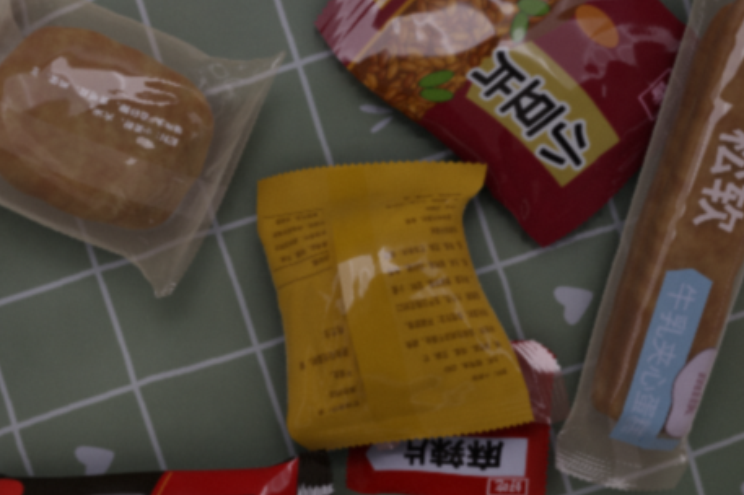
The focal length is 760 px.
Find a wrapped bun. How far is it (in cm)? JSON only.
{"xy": [134, 126], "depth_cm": 24.8}
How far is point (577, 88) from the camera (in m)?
0.277
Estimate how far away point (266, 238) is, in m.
0.284
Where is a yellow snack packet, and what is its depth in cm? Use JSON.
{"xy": [372, 228], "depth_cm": 26.0}
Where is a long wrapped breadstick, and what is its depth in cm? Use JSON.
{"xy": [650, 414], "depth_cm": 26.3}
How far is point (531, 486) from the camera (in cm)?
29.5
